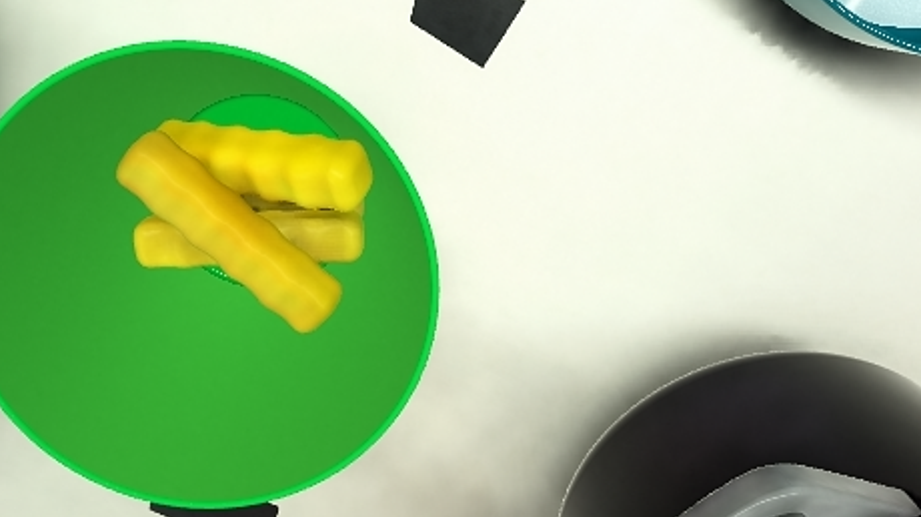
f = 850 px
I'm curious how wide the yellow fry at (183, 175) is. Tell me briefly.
Somewhere near 0.5 in.

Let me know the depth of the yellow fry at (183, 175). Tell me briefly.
Around 6.7 in.

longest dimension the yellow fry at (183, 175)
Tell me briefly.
Maybe 2.0 in.

